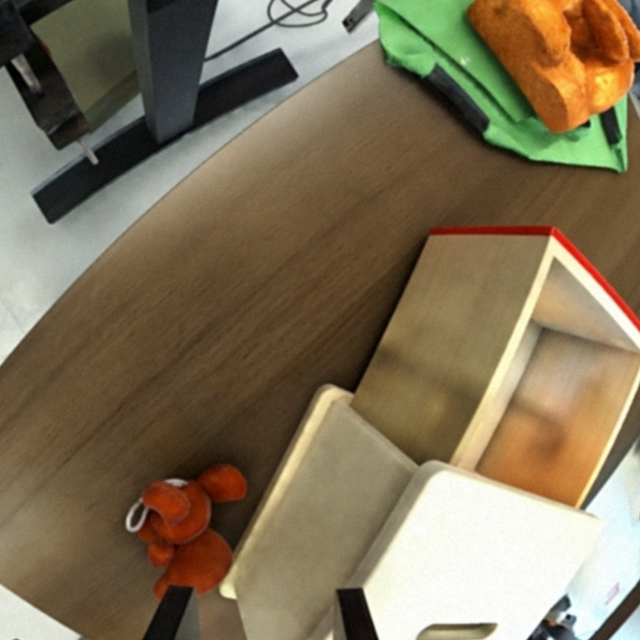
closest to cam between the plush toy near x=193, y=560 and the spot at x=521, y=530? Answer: The spot at x=521, y=530, I think.
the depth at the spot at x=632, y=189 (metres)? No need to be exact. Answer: Roughly 0.31 m from the viewpoint.
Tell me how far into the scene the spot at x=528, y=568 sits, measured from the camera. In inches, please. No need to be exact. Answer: I'd say 7 in.
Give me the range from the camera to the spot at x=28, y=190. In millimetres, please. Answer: The spot at x=28, y=190 sits about 739 mm away.
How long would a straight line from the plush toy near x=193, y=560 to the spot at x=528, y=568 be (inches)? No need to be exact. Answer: 7 in
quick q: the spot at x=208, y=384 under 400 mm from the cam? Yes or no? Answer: Yes.
